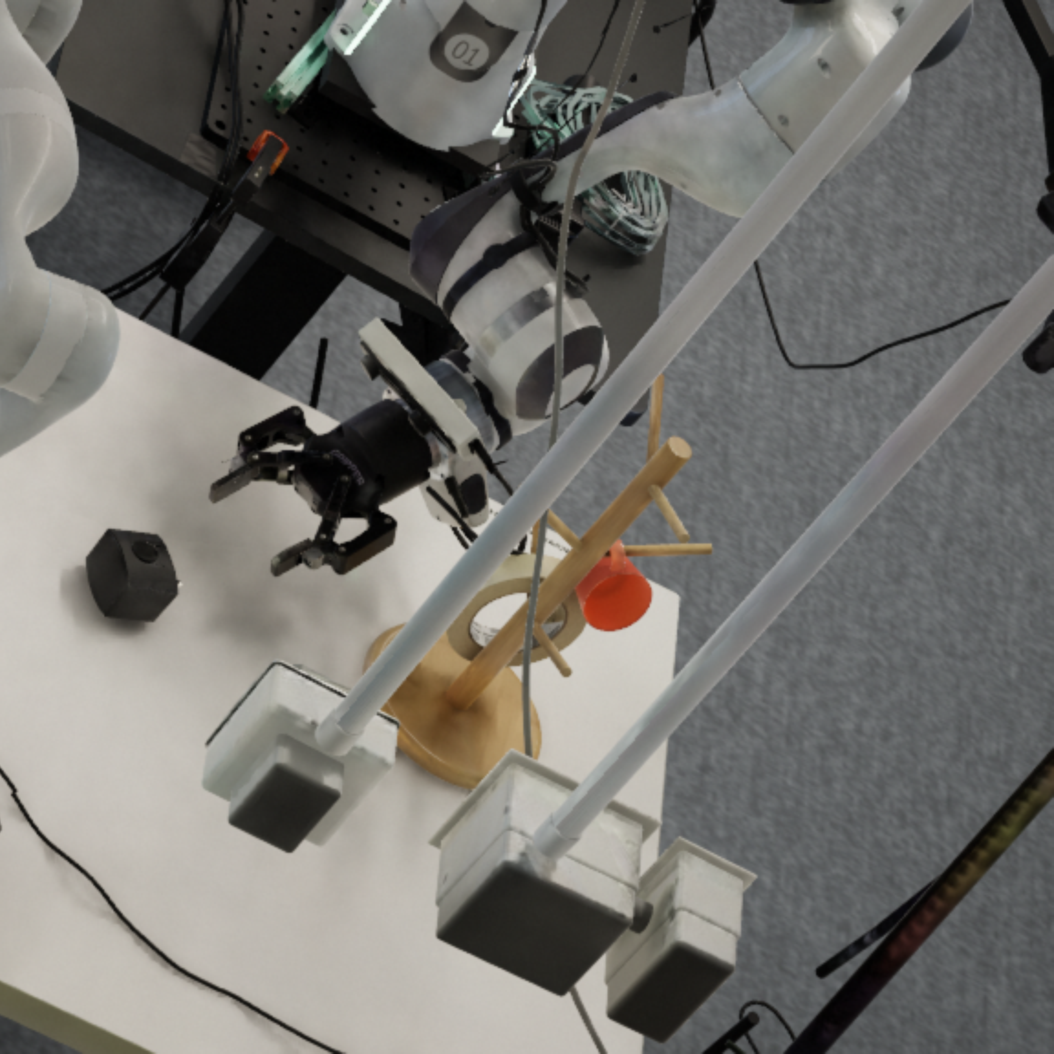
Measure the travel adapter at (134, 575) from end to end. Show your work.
Actual span ≈ 7.6 cm
Edge pixels: (86, 570), (179, 580)
Span in pixels = sqrt((179 - 86)^2 + (580 - 570)^2) = 94 px
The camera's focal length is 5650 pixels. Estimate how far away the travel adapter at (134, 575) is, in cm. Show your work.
Distance = focal length * actual span / span in pixels = 5650 * 7.6 / 94 = 456.8 cm
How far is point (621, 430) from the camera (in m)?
6.217
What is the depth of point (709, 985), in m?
4.011
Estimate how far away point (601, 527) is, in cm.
443.8
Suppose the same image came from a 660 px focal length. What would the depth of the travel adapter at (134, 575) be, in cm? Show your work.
Distance = focal length * actual span / span in pixels = 660 * 7.6 / 94 = 53.4 cm
